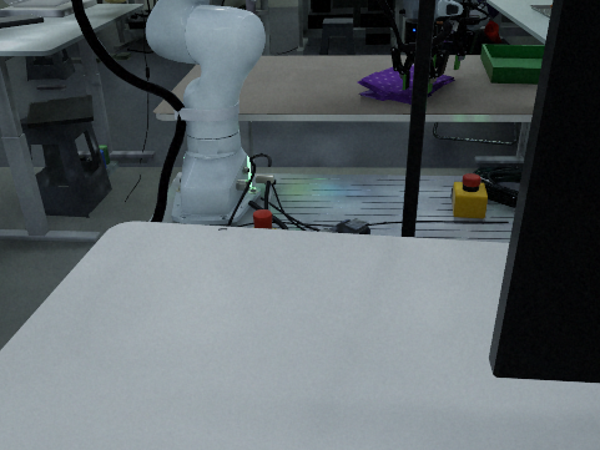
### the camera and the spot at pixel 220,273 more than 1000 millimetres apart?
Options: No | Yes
No

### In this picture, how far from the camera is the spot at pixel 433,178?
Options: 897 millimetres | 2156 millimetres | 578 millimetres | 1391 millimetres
1391 millimetres

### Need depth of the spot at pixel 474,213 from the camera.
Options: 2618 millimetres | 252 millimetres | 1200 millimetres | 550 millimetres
1200 millimetres

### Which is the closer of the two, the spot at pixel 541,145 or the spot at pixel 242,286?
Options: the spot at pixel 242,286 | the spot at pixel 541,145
the spot at pixel 541,145

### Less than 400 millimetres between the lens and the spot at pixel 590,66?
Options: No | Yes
Yes

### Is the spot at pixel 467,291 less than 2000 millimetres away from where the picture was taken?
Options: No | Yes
Yes

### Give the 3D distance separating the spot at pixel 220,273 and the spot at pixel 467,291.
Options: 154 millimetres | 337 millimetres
337 millimetres

